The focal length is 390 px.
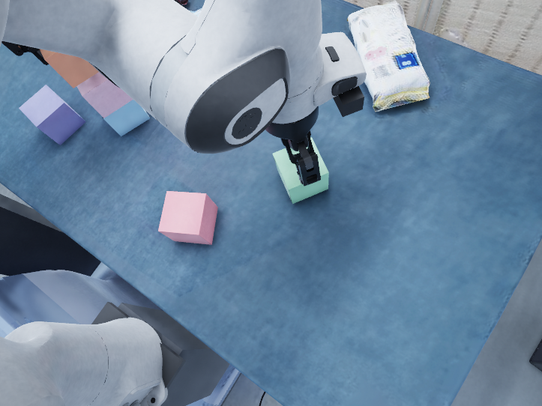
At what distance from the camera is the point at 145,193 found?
73.8cm

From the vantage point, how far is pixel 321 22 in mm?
347

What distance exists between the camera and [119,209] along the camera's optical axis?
735 mm

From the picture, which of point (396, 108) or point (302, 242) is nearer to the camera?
point (302, 242)

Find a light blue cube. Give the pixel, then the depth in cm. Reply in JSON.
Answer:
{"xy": [132, 120], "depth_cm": 77.3}

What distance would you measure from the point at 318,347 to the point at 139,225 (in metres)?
0.384

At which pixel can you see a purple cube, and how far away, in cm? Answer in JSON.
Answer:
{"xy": [58, 114], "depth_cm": 75.9}

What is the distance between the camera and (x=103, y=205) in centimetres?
74.2

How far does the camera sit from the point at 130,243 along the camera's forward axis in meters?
0.708

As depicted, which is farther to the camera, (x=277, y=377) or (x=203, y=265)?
(x=203, y=265)

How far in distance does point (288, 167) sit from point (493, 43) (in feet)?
2.387

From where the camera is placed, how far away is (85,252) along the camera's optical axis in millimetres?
1093

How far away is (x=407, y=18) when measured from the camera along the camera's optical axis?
102.2cm

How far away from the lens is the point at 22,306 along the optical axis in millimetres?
739

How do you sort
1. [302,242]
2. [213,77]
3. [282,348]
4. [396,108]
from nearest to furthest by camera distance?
[213,77]
[282,348]
[302,242]
[396,108]

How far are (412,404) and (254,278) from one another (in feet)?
0.974

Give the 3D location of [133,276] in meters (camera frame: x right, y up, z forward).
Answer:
(-0.242, -0.130, 0.685)

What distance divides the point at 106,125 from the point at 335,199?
49.5cm

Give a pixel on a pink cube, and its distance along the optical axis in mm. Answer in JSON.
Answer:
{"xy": [179, 210], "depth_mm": 639}

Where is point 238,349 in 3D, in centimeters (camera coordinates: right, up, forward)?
(-5.3, -23.3, 61.9)
